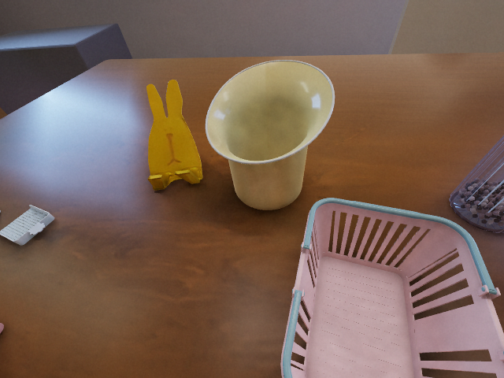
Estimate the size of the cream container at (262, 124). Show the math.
Actual size ≈ 19.2 cm
Opposite edges: (236, 194), (290, 60)
Size in the image = sqrt((290 - 236)^2 + (194 - 60)^2) = 144 px
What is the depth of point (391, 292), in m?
0.23
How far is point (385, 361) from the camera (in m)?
0.20
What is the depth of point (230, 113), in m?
0.30
